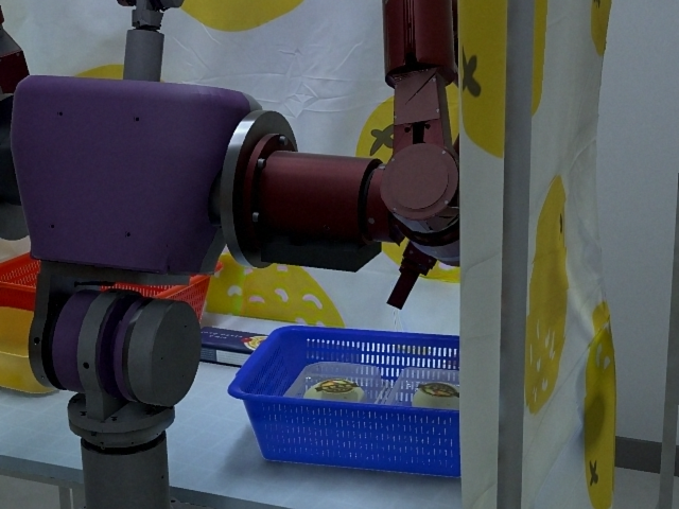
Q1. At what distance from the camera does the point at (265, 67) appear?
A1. ~2.22 m

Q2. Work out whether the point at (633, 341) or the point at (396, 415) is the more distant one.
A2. The point at (633, 341)

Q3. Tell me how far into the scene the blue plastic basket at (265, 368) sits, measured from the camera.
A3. ~1.90 m

